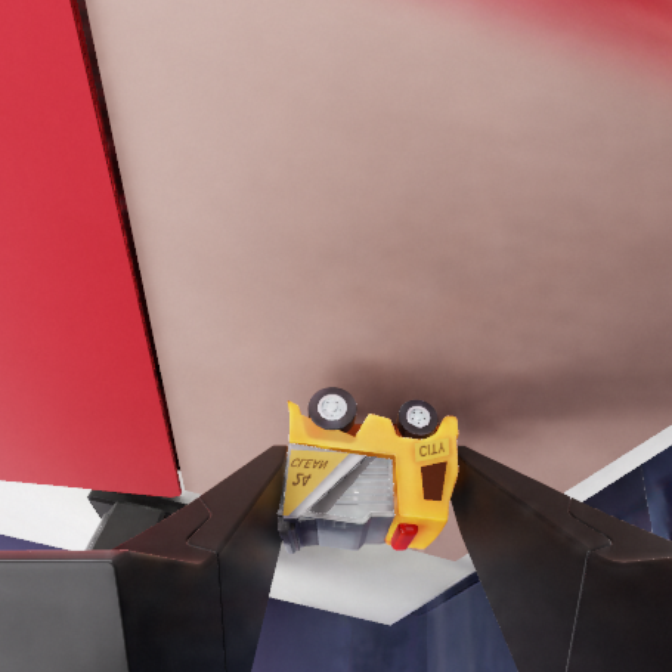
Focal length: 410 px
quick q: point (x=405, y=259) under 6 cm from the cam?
No.
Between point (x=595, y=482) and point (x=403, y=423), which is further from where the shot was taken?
Point (x=595, y=482).
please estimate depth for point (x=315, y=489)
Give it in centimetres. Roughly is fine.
9 cm.
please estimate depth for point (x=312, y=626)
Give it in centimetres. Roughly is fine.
38 cm.
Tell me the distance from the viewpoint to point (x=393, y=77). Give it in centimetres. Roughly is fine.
7 cm.
